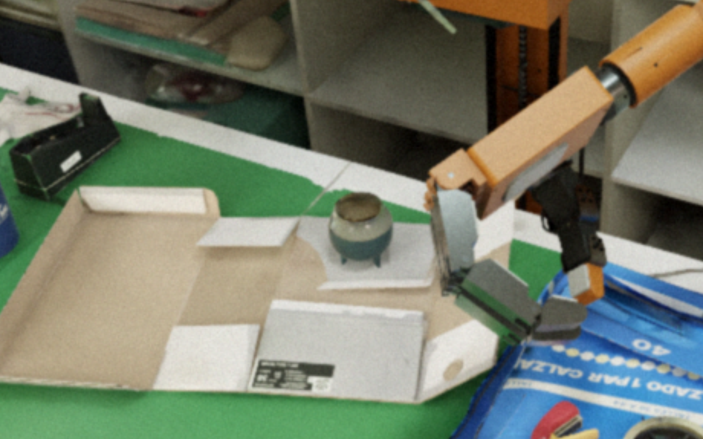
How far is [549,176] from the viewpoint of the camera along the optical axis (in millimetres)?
952

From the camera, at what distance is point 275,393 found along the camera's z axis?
122.4 cm

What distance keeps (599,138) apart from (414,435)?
1327 millimetres

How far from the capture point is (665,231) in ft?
9.089

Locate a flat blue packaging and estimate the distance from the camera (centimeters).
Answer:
(647, 323), 111.3 centimeters

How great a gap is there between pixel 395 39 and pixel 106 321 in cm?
156.9

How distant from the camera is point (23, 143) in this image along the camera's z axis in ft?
5.040

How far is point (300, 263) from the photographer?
138.6 cm

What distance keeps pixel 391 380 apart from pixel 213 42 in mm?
1668

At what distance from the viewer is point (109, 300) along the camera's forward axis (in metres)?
1.379

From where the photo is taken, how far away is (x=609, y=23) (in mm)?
2596

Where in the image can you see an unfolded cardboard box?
(92, 283)

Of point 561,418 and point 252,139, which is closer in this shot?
point 561,418

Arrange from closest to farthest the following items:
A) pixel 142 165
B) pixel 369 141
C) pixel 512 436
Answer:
pixel 512 436, pixel 142 165, pixel 369 141

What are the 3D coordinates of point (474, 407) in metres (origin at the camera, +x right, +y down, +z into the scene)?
(0.129, 0.197, 1.128)

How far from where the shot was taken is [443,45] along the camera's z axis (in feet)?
8.859

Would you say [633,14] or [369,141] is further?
[369,141]

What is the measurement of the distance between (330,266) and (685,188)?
1.079 meters

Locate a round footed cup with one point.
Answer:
[367,224]

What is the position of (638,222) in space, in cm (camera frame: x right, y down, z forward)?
(69.8, 0.8, 258.2)
